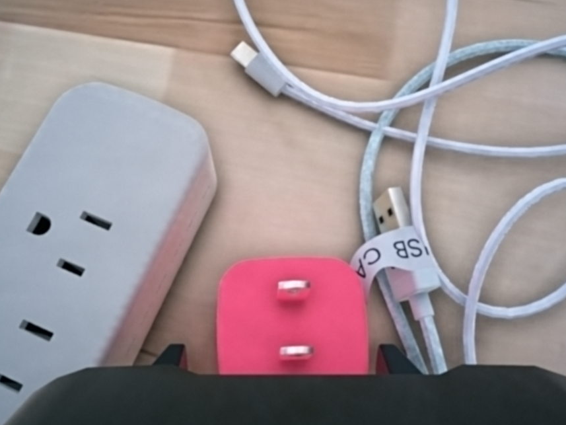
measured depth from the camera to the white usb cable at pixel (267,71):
181 mm
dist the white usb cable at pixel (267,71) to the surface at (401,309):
84 mm
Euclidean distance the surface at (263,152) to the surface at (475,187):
67 mm
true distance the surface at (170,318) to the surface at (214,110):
68 mm
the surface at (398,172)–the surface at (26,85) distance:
124 mm
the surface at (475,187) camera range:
178 mm
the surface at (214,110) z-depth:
184 mm
